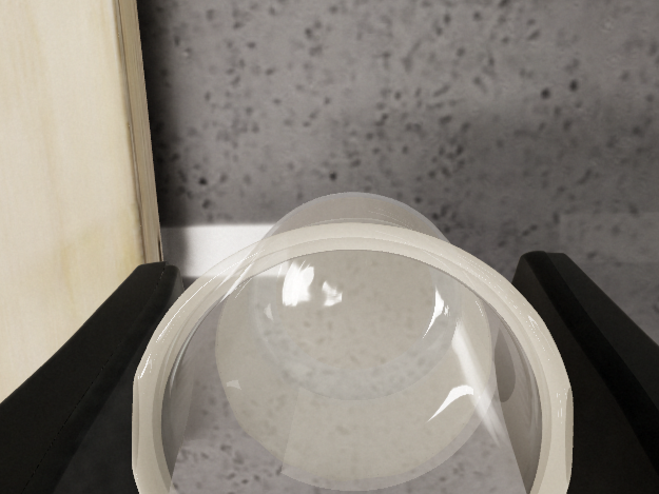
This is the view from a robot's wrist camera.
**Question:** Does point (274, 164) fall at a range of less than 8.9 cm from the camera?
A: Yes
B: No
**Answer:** B

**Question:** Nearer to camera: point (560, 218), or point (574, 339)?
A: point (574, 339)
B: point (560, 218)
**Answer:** A

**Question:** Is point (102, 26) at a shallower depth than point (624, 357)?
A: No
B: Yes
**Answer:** A

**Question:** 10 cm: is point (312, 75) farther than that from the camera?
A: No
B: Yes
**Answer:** B

